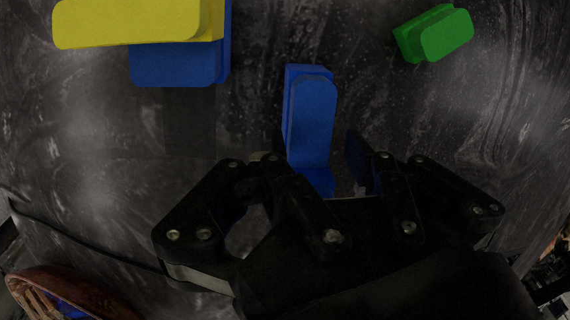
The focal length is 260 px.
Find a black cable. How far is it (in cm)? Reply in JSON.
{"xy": [120, 259], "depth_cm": 29.5}
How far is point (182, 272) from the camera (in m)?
0.073
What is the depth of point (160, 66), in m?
0.153
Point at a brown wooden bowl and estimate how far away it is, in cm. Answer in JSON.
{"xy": [86, 293], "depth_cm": 27.0}
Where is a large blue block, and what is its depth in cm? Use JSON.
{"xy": [306, 132], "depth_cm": 17.0}
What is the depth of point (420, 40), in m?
0.165
